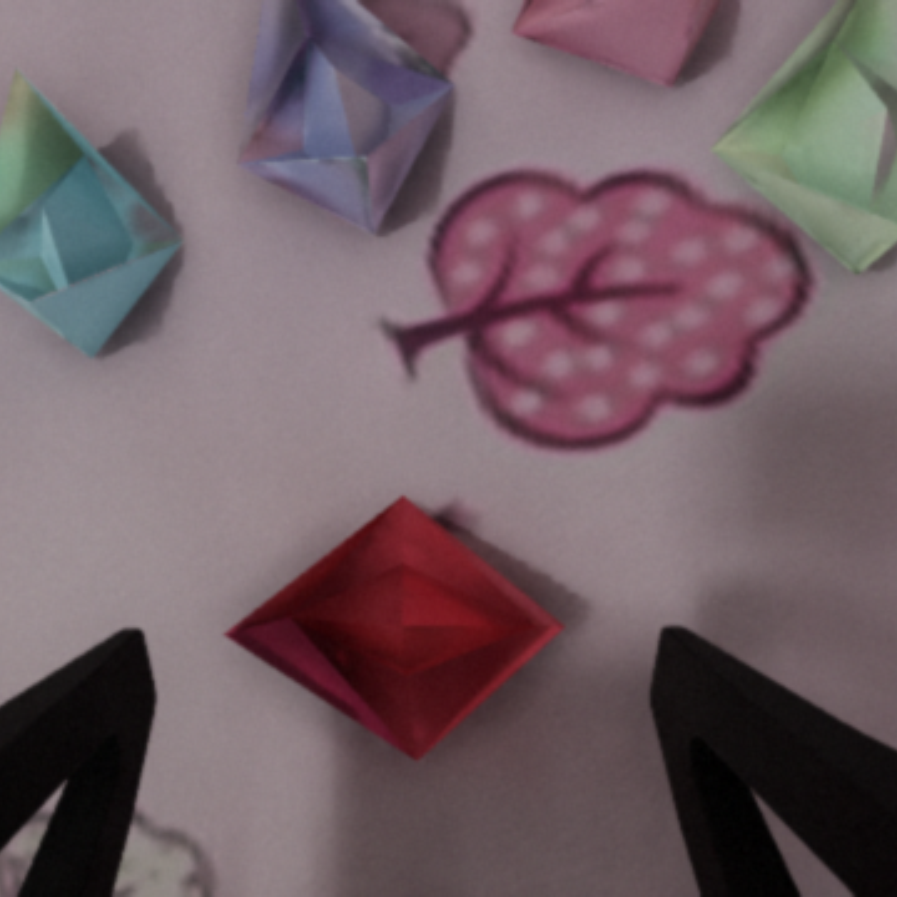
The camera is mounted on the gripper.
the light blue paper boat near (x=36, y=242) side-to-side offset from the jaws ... left 8.7 centimetres
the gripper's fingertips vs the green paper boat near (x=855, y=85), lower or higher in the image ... lower
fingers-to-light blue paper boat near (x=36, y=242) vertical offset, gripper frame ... up 4.0 centimetres
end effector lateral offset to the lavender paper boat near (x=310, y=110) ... left 2.1 centimetres
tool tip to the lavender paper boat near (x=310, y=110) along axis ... 10.1 centimetres
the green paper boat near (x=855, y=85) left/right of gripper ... right
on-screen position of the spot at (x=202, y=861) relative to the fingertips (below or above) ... below
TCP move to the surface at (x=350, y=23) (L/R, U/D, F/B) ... left 1.2 centimetres, up 8.7 centimetres, forward 10.6 centimetres
